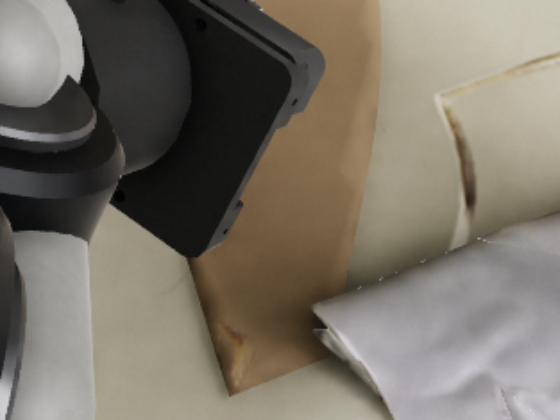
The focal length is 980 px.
Of the point at (x=117, y=11) and the point at (x=45, y=186), the one nearer the lens is the point at (x=45, y=186).
The distance from the point at (x=83, y=213) to the point at (x=45, y=186) is 12 mm.
Taking depth into account, the point at (x=117, y=11) and the point at (x=238, y=18) are 42 mm apart.
Relative to the point at (x=77, y=120), the point at (x=378, y=49) is further back by 214 mm.
